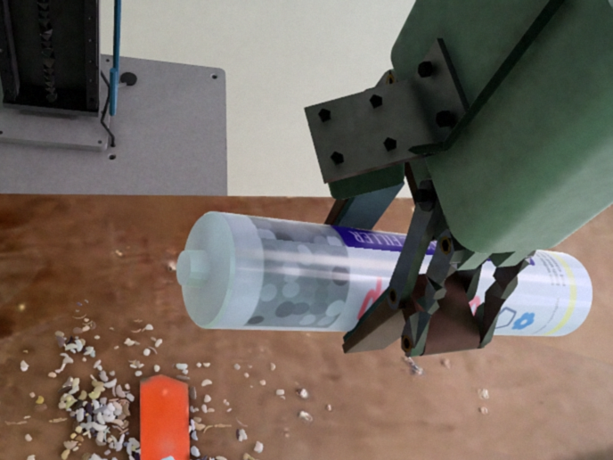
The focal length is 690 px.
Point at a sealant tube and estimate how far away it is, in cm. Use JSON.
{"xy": [336, 267], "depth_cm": 28.3}
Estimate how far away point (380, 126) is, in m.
0.208
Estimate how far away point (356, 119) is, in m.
0.211
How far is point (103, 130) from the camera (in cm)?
110.4
